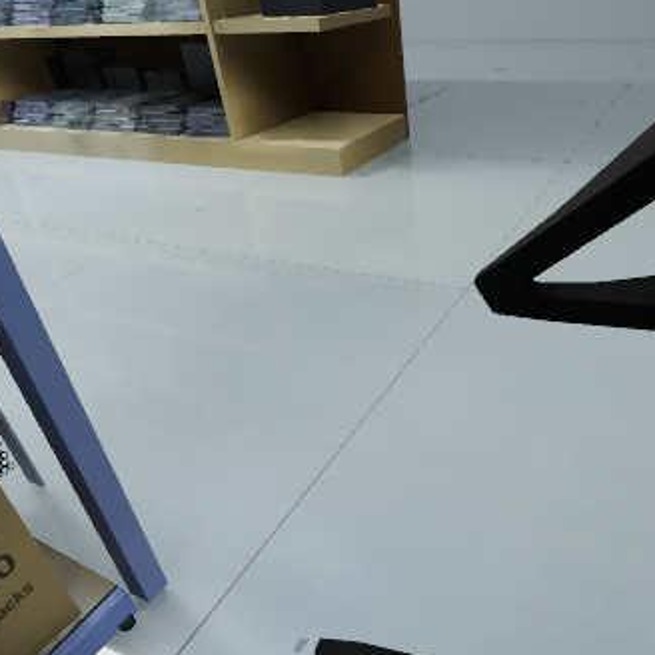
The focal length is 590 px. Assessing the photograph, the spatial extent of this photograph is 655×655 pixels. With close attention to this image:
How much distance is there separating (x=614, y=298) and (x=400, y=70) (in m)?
1.900

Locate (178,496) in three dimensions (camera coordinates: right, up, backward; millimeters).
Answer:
(-159, -192, -706)

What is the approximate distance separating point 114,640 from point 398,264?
2.558 feet

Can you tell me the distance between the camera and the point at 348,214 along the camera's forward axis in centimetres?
141.9

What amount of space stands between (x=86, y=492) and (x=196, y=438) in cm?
28.0

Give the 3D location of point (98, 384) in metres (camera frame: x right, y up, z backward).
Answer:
(-0.320, -0.085, -0.939)

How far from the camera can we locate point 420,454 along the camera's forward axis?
0.690 metres

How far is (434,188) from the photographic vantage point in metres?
1.506

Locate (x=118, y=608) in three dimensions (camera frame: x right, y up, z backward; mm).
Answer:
(-177, -251, -563)

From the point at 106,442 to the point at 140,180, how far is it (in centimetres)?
123.3

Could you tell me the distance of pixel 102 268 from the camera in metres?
1.324

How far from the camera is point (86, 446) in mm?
497

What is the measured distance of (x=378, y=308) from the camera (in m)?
1.008

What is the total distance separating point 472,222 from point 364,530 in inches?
33.53

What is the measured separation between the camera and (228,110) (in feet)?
5.884

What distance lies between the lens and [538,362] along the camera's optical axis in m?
0.804

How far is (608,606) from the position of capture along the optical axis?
0.483 metres
